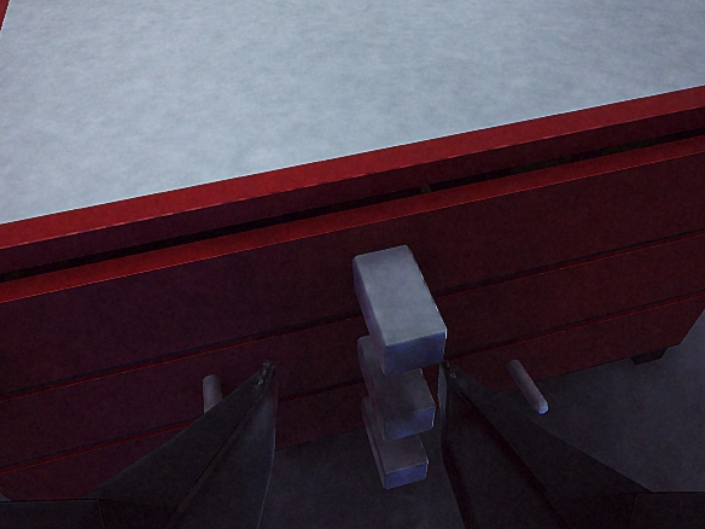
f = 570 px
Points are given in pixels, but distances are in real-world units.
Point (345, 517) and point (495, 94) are 6.0 in apart.
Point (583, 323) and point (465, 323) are 1.9 in apart.
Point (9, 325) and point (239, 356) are 2.1 in apart.
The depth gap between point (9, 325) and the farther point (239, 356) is 1.2 in.
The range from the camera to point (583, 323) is 7.4 in.
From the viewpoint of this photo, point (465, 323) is 6.6 in away.
